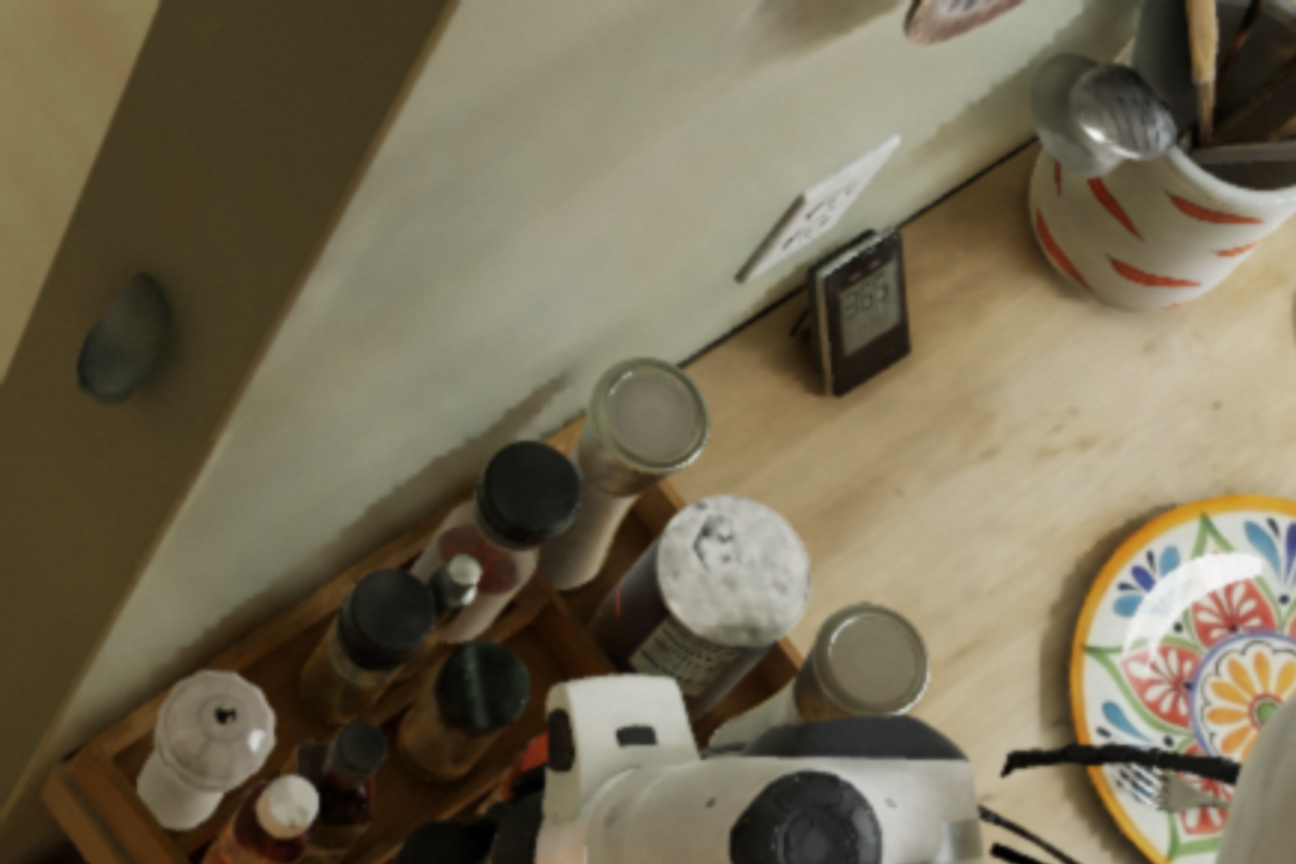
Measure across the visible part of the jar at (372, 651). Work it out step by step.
Real span ~ 4.4 cm
Edges: (335, 619), (396, 673)
Span in pixels = sqrt((396 - 335)**2 + (673 - 619)**2) = 81 px
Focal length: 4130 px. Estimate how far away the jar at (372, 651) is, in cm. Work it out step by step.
Distance = focal length * real span / span in pixels = 4130 * 4.4 / 81 = 224.3 cm
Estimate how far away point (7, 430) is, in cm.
191.4
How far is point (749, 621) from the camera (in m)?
2.19
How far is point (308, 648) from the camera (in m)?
2.24
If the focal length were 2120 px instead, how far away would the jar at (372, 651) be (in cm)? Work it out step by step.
Distance = focal length * real span / span in pixels = 2120 * 4.4 / 81 = 115.2 cm
